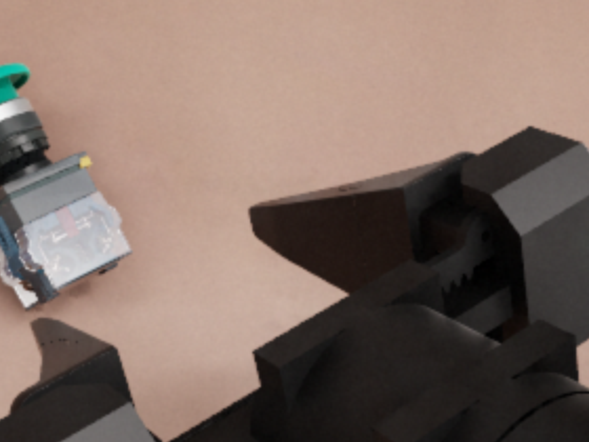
Input: Could you estimate how far the spot at pixel column 34, row 219 is from the camera? Tell me briefly.
Output: Close to 41.2 centimetres.
Input: Between the green button near column 64, row 234 and the spot at pixel column 505, row 297, which is nearer the lens? Tell me briefly.
Output: Pretty sure it's the spot at pixel column 505, row 297.
Input: between the spot at pixel column 482, row 274 and the spot at pixel column 224, row 205 which is further from camera
Tell me briefly.
Output: I think the spot at pixel column 224, row 205.
Input: Is the spot at pixel column 552, row 186 nearer to the camera than the spot at pixel column 421, row 59, or the other way round? Tell me briefly.
Output: I'd say the spot at pixel column 552, row 186.
Input: Give the depth of the spot at pixel column 95, row 57 relative to the camera. Tell me briefly.
Output: Its depth is about 48.5 centimetres.
